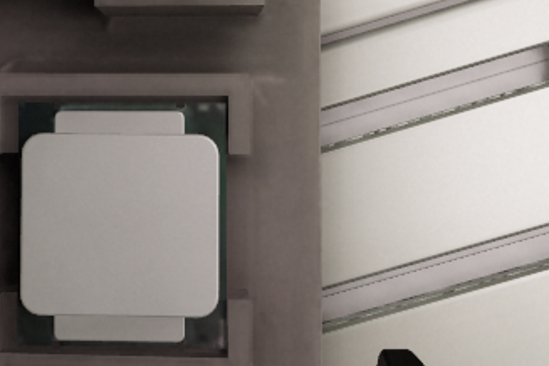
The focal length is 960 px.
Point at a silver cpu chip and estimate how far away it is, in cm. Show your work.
Location: (125, 239)
Edges: (121, 102), (121, 347)
Span in the image = 347 - 102 = 245 px
Actual span ~ 5.2 cm
Distance from the camera = focal length * actual span / span in the image = 960 * 5.2 / 245 = 20.4 cm
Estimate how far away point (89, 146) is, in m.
0.204
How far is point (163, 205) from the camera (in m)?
0.202
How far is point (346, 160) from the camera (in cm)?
22.2
